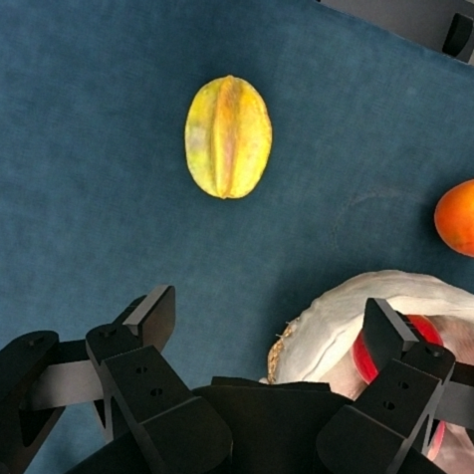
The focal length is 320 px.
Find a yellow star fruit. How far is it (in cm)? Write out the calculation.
Location: (241, 154)
Edges: (228, 75), (228, 196)
Size in pixels = 196 − 75 = 121 px
Actual size ≈ 9.1 cm
Depth = focal length × actual size / size in pixels = 320 × 9.1 / 121 = 24.1 cm
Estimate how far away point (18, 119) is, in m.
0.286
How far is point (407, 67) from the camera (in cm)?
29.7
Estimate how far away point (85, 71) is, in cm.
28.1
